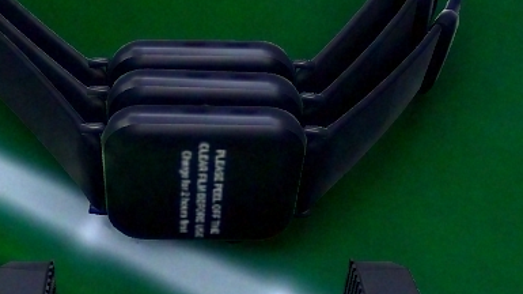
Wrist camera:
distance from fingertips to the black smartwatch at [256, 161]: 1.5in.
